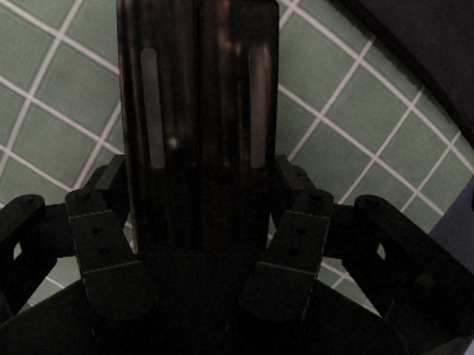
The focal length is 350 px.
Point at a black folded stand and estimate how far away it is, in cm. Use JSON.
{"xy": [192, 161], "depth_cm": 13.6}
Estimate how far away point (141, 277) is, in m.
0.06
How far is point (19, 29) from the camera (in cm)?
17.1
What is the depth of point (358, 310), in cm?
6.1
